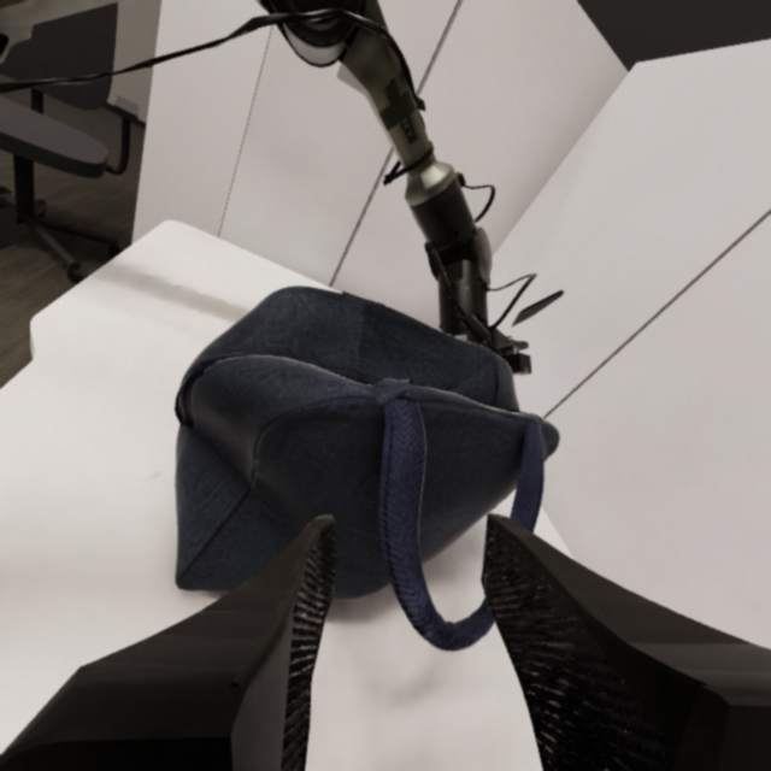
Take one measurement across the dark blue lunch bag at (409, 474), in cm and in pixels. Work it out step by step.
Real size ≈ 21.3 cm
Edges: (178, 420), (540, 506)
Size in pixels = √((540 − 178)² + (506 − 420)²) = 372 px
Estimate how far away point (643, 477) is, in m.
0.377
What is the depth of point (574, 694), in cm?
5.5
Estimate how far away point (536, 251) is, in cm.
63.0
